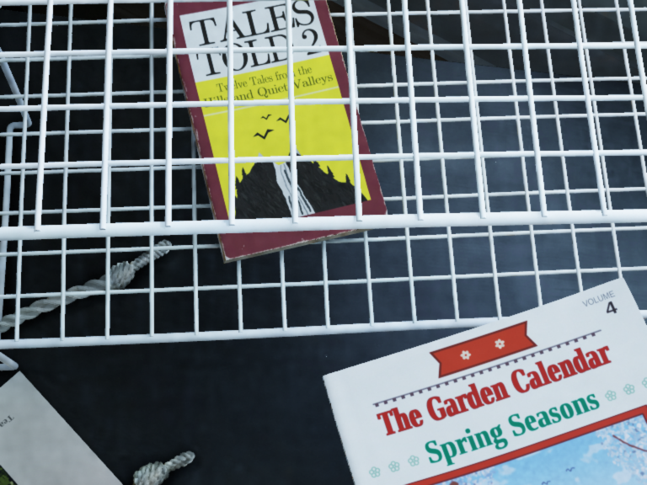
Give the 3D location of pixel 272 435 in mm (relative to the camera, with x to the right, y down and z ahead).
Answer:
(-40, 151, 763)

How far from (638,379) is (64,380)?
504 millimetres

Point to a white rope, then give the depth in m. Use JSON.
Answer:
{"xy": [147, 471], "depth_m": 0.729}

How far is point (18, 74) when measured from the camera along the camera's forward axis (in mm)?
848

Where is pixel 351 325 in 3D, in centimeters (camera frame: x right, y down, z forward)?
(1.7, 5.1, 60.2)

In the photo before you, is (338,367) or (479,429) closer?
(479,429)

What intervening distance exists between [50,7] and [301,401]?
0.42 meters

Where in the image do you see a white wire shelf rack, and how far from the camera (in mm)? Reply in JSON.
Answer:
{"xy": [114, 339], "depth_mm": 590}

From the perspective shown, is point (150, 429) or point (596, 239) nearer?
point (150, 429)

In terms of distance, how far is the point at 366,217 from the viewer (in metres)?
0.42

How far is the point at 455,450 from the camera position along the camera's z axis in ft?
1.28

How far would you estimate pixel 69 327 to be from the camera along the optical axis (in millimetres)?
782

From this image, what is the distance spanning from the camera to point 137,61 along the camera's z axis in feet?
2.81

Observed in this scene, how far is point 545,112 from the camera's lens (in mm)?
863

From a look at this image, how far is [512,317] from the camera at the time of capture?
41.4 centimetres

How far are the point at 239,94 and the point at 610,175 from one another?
37.7 centimetres

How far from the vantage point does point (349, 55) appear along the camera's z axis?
439 mm

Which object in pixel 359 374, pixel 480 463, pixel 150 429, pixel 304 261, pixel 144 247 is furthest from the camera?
pixel 304 261

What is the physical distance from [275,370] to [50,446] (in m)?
0.18
